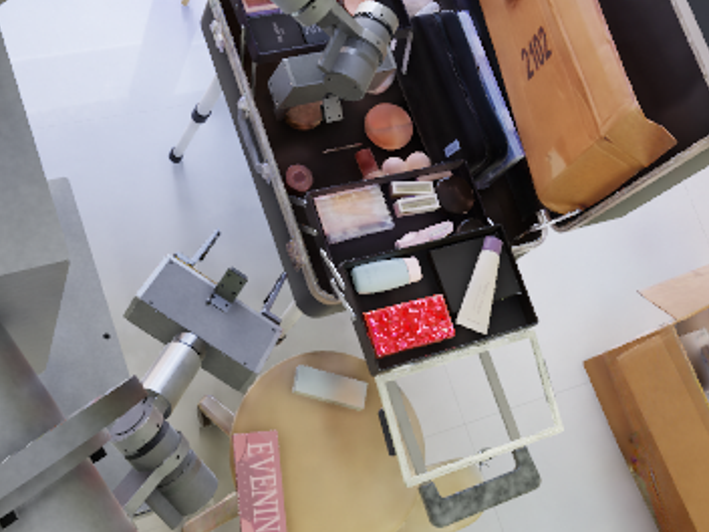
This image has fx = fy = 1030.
Need depth of the brown cardboard at pixel (569, 65) from the camera. Report lengths in meters. Answer in a sentence.
The depth is 1.4m.

Measured side to side, is the dark round compact at pixel (448, 194) larger than 0.03m?
yep

Give the depth of the pale blue cosmetic container at pixel (391, 271) relative to the camera. Report lengths in meters. Tell me briefly.
Depth: 1.4m.

